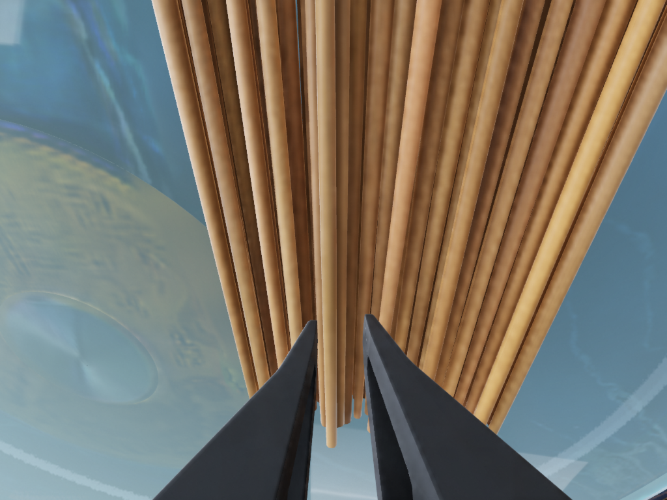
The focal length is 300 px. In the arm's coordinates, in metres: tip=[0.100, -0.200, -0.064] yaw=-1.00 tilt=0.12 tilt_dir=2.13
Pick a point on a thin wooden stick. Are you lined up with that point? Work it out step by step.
Thin wooden stick: at (378, 52)
Spot straight below the gripper: (347, 275)
Offset right in the image ≈ 0.006 m
Offset up in the image ≈ 0.089 m
Image right, in the arm's axes = (cos(yaw), sin(yaw)) = (cos(-1.00), sin(-1.00)) = (0.540, -0.841)
Image up, in the arm's axes = (-sin(yaw), cos(yaw)) = (0.841, 0.540)
Move = offset right · image right + offset up · image up = 0.006 · (0.540, -0.841) + 0.089 · (0.841, 0.540) = (0.078, 0.043) m
Target = tip + move = (0.100, -0.200) + (0.078, 0.043) = (0.178, -0.157) m
Distance to move = √(0.078² + 0.043²) = 0.089 m
Lined up (within 0.02 m)? 0.089 ≥ 0.02, so no
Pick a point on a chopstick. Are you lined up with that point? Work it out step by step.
Chopstick: at (422, 30)
Spot straight below the gripper: (347, 275)
Offset right in the image ≈ 0.019 m
Offset up in the image ≈ 0.095 m
Image right, in the arm's axes = (cos(yaw), sin(yaw)) = (cos(-1.00), sin(-1.00)) = (0.540, -0.841)
Image up, in the arm's axes = (-sin(yaw), cos(yaw)) = (0.841, 0.540)
Move = offset right · image right + offset up · image up = 0.019 · (0.540, -0.841) + 0.095 · (0.841, 0.540) = (0.090, 0.035) m
Target = tip + move = (0.100, -0.200) + (0.090, 0.035) = (0.190, -0.165) m
Distance to move = √(0.090² + 0.035²) = 0.097 m
Lined up (within 0.02 m)? 0.097 ≥ 0.02, so no
